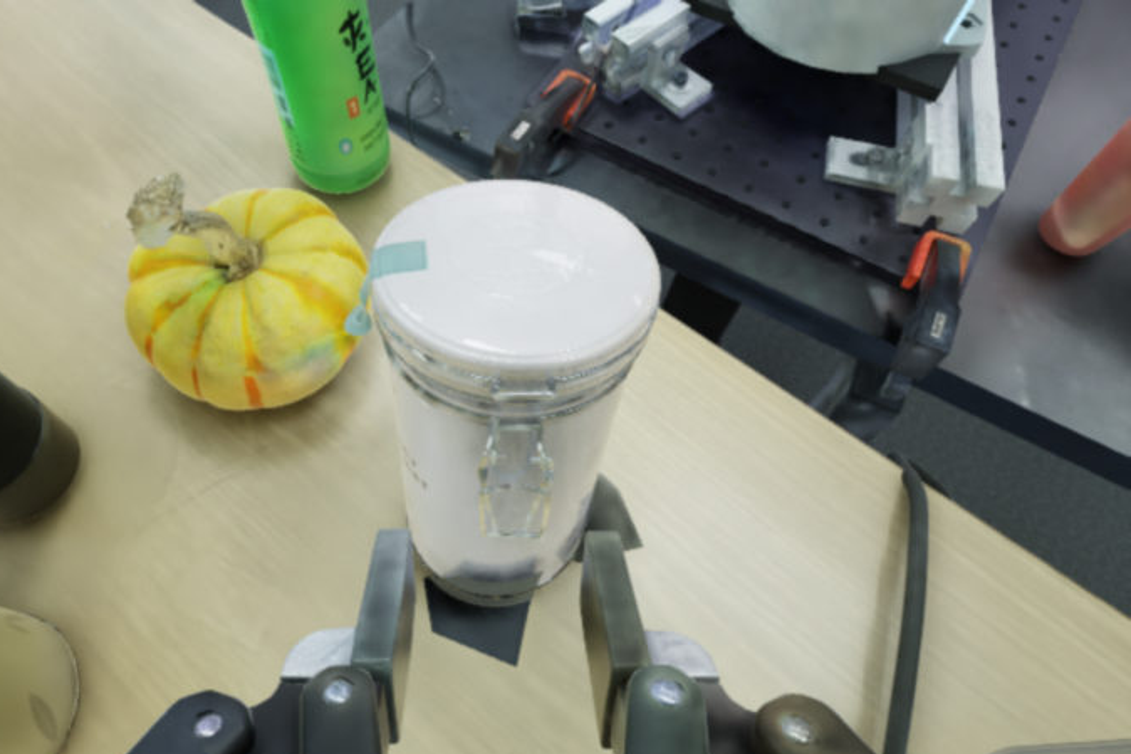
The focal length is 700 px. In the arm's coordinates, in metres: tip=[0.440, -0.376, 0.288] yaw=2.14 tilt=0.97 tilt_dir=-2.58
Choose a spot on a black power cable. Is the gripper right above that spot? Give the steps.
Black power cable: pixel (898, 753)
Spot straight below the gripper: (490, 665)
Gap right in the picture: about 0.172 m
Gap up in the picture: about -0.038 m
Picture right, in the arm's axes = (cos(yaw), sin(yaw)) = (cos(2.14), sin(2.14)) = (-0.539, 0.842)
Picture up, in the arm's axes = (-sin(yaw), cos(yaw)) = (-0.842, -0.539)
Move = gap right * picture right + gap up * picture up = 0.172 * (-0.539, 0.842) + (-0.038) * (-0.842, -0.539) = (-0.061, 0.165) m
Target = tip + move = (0.440, -0.376) + (-0.061, 0.165) = (0.379, -0.211) m
Distance to move = sqrt((-0.061)^2 + 0.165^2) = 0.176 m
Lined up (within 0.02 m)? 0.176 >= 0.02, so no
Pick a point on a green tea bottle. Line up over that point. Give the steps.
Green tea bottle: pixel (312, 116)
Spot straight below the gripper: (490, 665)
Gap right in the picture: about -0.103 m
Gap up in the picture: about 0.294 m
Picture right, in the arm's axes = (cos(yaw), sin(yaw)) = (cos(2.14), sin(2.14)) = (-0.539, 0.842)
Picture up, in the arm's axes = (-sin(yaw), cos(yaw)) = (-0.842, -0.539)
Move = gap right * picture right + gap up * picture up = -0.103 * (-0.539, 0.842) + 0.294 * (-0.842, -0.539) = (-0.192, -0.245) m
Target = tip + move = (0.440, -0.376) + (-0.192, -0.245) = (0.248, -0.621) m
Distance to move = sqrt((-0.192)^2 + (-0.245)^2) = 0.311 m
Lined up before the move (within 0.02 m)? 0.311 >= 0.02, so no
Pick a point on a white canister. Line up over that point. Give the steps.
White canister: pixel (509, 447)
Spot straight below the gripper: (490, 665)
Gap right in the picture: about 0.005 m
Gap up in the picture: about 0.053 m
Picture right, in the arm's axes = (cos(yaw), sin(yaw)) = (cos(2.14), sin(2.14)) = (-0.539, 0.842)
Picture up, in the arm's axes = (-sin(yaw), cos(yaw)) = (-0.842, -0.539)
Move = gap right * picture right + gap up * picture up = 0.005 * (-0.539, 0.842) + 0.053 * (-0.842, -0.539) = (-0.047, -0.024) m
Target = tip + move = (0.440, -0.376) + (-0.047, -0.024) = (0.393, -0.400) m
Distance to move = sqrt((-0.047)^2 + (-0.024)^2) = 0.053 m
Lined up before the move (within 0.02 m)? 0.053 >= 0.02, so no
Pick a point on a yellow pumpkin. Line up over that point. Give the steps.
Yellow pumpkin: pixel (272, 316)
Spot straight below the gripper: (490, 665)
Gap right in the picture: about -0.107 m
Gap up in the picture: about 0.154 m
Picture right, in the arm's axes = (cos(yaw), sin(yaw)) = (cos(2.14), sin(2.14)) = (-0.539, 0.842)
Picture up, in the arm's axes = (-sin(yaw), cos(yaw)) = (-0.842, -0.539)
Move = gap right * picture right + gap up * picture up = -0.107 * (-0.539, 0.842) + 0.154 * (-0.842, -0.539) = (-0.072, -0.173) m
Target = tip + move = (0.440, -0.376) + (-0.072, -0.173) = (0.368, -0.549) m
Distance to move = sqrt((-0.072)^2 + (-0.173)^2) = 0.187 m
Lined up before the move (within 0.02 m)? 0.187 >= 0.02, so no
